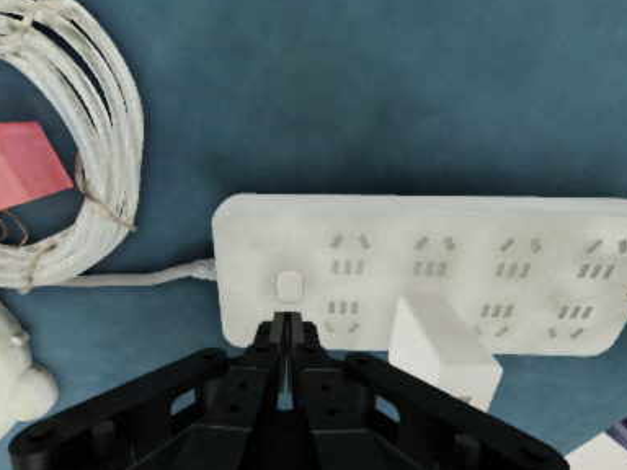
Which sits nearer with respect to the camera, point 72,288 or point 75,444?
point 75,444

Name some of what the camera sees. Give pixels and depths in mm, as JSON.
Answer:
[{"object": "power strip cable", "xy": [178, 273], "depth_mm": 171}, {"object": "red cube", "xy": [12, 173], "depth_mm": 129}, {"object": "white power strip", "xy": [480, 243], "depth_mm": 162}]

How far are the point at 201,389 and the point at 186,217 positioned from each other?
0.109 m

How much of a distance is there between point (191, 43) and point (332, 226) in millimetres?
111

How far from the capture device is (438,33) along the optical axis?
15.4cm

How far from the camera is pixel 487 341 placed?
18.6 centimetres

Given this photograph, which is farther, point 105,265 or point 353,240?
point 105,265

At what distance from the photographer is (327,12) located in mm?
147

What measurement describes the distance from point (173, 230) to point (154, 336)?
0.088 meters

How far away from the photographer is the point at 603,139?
7.01 inches

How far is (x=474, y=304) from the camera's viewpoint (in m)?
0.176

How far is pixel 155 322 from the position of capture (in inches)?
7.90

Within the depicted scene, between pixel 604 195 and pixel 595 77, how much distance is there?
6.4 centimetres

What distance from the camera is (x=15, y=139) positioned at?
13.5cm

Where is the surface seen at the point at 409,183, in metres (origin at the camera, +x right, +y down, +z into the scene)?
(0.051, -0.027, 0.179)

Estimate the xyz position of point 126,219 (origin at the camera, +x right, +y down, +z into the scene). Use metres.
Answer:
(-0.110, -0.008, 0.166)

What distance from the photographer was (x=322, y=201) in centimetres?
15.5

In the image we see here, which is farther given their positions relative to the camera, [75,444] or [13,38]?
[13,38]
